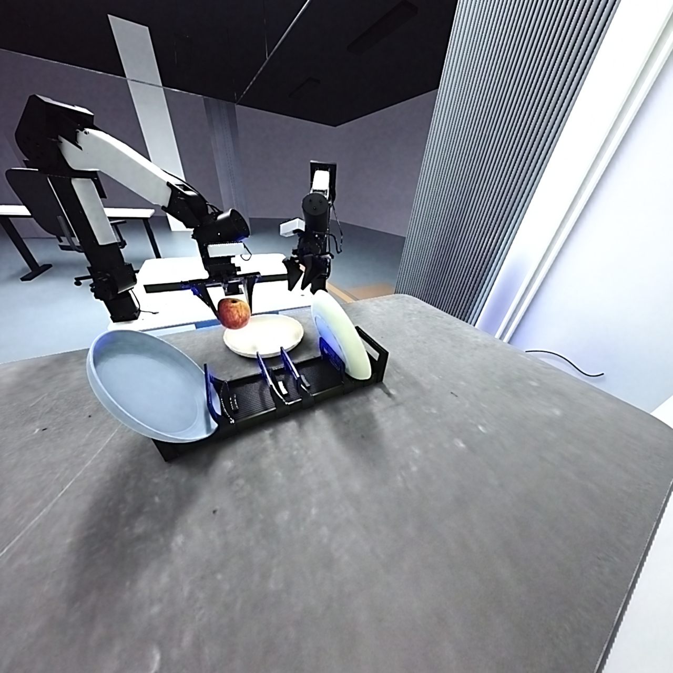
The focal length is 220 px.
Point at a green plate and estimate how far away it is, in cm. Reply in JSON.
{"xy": [345, 348], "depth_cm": 36.9}
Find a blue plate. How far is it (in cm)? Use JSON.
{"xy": [116, 374], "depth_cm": 28.7}
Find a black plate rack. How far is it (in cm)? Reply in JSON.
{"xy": [309, 384], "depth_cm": 44.9}
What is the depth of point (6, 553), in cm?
23.6
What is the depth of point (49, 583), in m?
0.221
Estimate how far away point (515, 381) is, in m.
0.522
